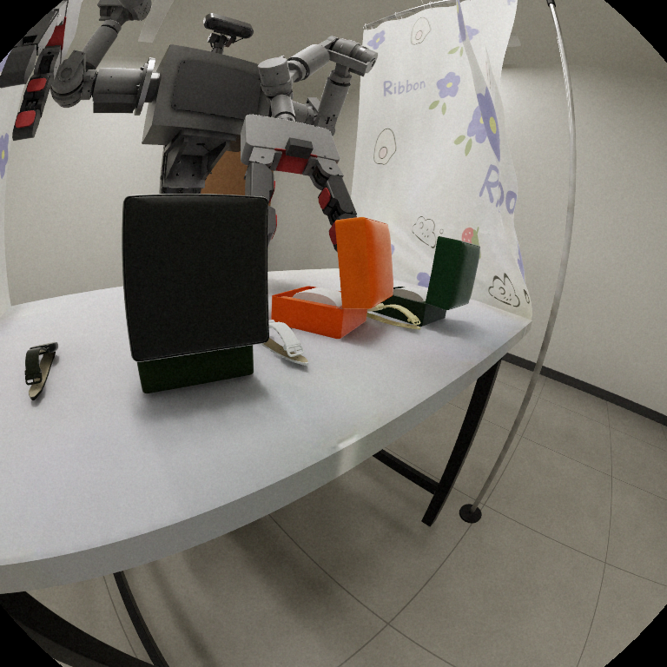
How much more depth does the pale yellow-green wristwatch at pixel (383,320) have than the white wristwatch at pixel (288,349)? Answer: Roughly 17.2 centimeters farther from the camera.
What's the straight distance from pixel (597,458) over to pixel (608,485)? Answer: The distance is about 22.4 centimeters.
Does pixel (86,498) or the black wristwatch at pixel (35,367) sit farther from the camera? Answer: I think the black wristwatch at pixel (35,367).
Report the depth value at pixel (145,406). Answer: Estimated at 18.6 centimeters.
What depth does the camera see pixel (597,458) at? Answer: It's roughly 104.7 centimeters from the lens.
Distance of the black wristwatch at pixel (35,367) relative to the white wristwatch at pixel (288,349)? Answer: I'd say 24.3 centimeters.
